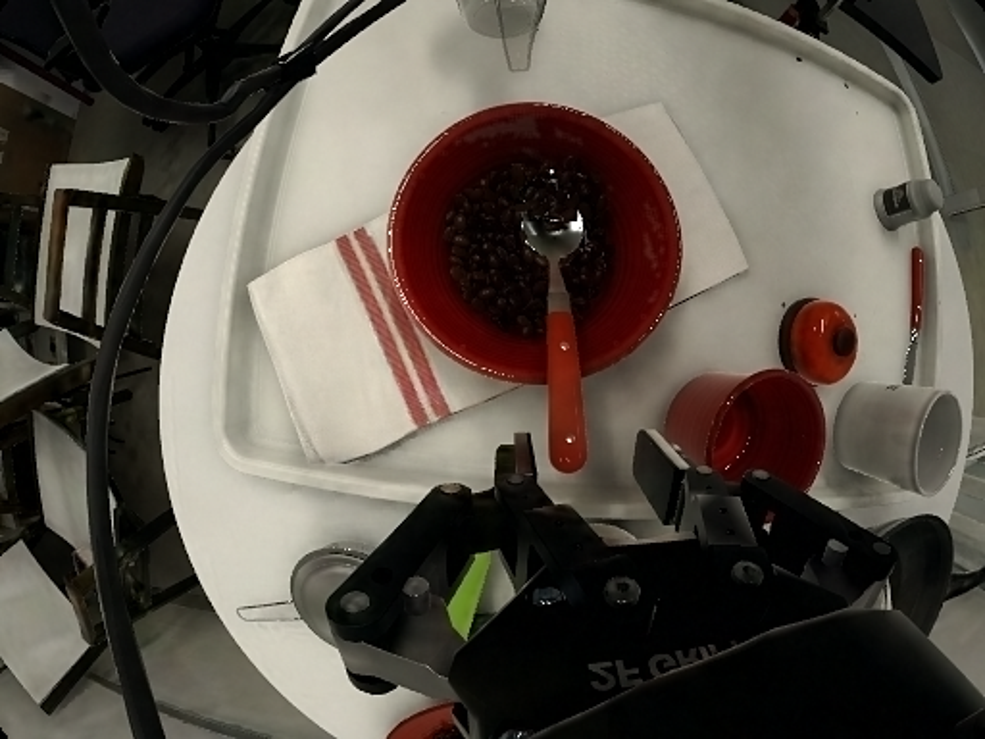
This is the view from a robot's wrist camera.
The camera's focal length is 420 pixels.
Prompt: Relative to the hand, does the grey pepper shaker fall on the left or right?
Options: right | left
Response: right

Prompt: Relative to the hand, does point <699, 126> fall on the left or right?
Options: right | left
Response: right

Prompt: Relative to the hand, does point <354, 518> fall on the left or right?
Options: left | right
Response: left

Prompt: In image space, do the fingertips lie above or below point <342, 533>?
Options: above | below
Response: above

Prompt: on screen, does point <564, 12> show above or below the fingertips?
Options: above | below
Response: above

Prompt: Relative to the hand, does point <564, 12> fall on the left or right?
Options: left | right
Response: right

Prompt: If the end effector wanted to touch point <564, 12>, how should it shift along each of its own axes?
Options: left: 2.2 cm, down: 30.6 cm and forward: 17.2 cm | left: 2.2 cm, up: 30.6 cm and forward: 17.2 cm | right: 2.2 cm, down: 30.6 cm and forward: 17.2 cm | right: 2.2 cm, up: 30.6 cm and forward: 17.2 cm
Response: right: 2.2 cm, up: 30.6 cm and forward: 17.2 cm

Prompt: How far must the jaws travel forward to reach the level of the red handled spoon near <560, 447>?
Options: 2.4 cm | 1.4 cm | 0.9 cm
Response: 2.4 cm

